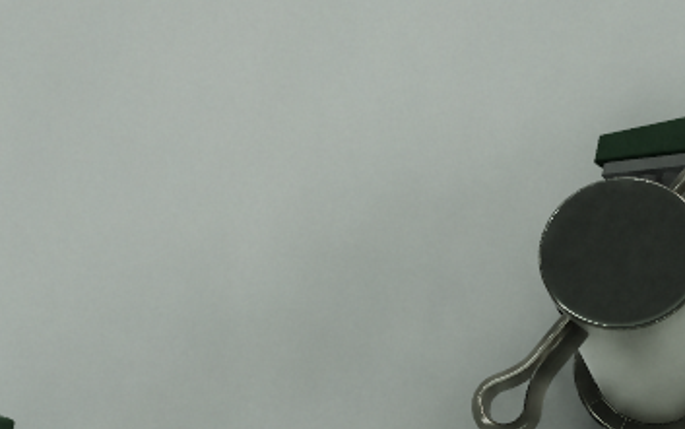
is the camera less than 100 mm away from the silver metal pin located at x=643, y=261 No
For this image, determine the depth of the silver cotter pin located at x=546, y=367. ~129 mm
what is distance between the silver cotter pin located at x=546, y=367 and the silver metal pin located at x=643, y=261 ~17 mm
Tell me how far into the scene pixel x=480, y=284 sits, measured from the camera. ~200 mm
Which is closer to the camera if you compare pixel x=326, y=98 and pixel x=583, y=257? Pixel x=583, y=257
